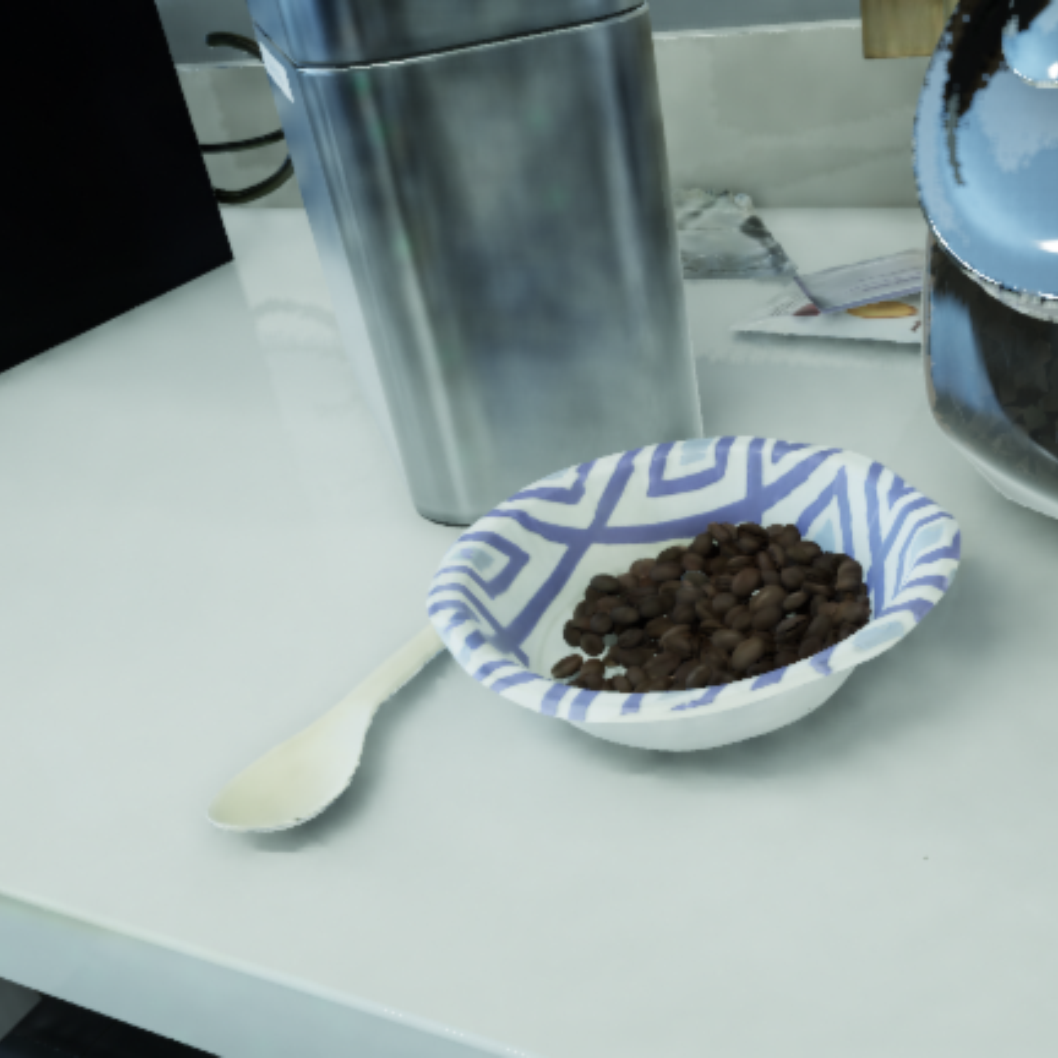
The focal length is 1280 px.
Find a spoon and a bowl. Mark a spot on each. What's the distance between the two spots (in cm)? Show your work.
Spoon: at (248, 804), depth ≈ 34.9 cm
Bowl: at (863, 508), depth ≈ 39.7 cm
Gap across the image ≈ 19.3 cm
Depth gap = 39.7 - 34.9 = 4.8 cm
Distance = sqrt(gap across the image^2 + depth gap^2) = sqrt(19.3^2 + 4.8^2) = 19.9 cm
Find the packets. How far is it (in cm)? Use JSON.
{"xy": [904, 309], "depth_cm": 59.4}
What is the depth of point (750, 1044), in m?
0.267
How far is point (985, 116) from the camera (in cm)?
34.4
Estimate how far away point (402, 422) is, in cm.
46.7
